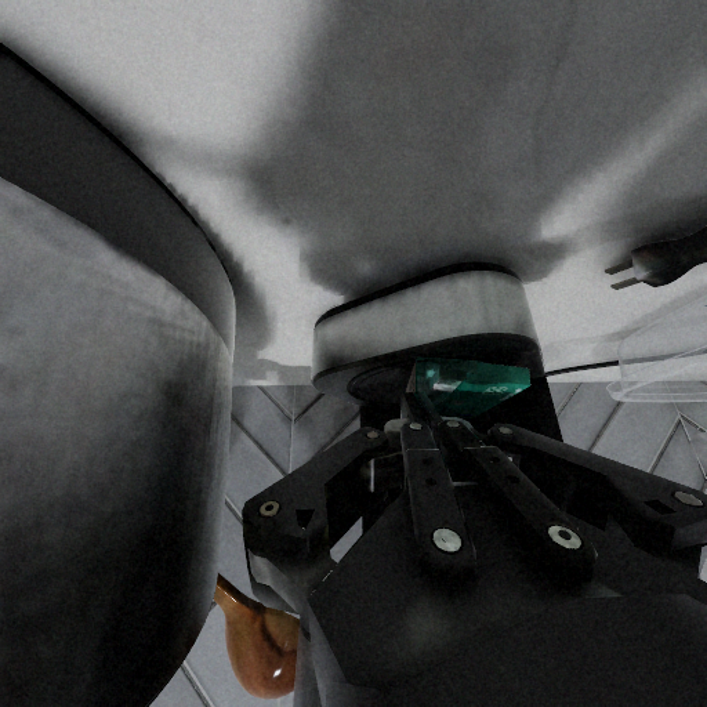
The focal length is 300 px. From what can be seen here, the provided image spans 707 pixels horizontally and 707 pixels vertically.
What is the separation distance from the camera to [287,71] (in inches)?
3.35

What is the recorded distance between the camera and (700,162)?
4.40 inches

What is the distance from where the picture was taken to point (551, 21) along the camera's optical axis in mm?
77

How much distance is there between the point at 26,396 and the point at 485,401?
0.192 metres

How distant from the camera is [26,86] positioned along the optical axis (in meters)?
0.080

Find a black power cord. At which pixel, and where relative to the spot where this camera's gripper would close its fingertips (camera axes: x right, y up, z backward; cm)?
[667, 254], offset (11.3, 7.6, 2.7)

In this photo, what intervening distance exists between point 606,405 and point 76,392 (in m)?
0.465

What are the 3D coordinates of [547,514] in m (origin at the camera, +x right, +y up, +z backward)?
(0.046, -0.038, -0.072)

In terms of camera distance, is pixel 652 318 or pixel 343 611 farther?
pixel 652 318

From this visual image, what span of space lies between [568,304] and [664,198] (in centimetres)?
8.4

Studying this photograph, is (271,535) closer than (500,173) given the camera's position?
Yes

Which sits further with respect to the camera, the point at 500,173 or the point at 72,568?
the point at 500,173

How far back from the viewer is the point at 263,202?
0.125 m

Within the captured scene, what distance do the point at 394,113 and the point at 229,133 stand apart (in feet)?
0.176

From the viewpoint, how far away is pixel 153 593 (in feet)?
0.280

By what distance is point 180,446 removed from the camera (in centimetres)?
10.2

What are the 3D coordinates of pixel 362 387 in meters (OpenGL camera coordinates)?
(0.006, -0.023, -0.208)

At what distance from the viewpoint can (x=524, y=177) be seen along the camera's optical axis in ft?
0.382
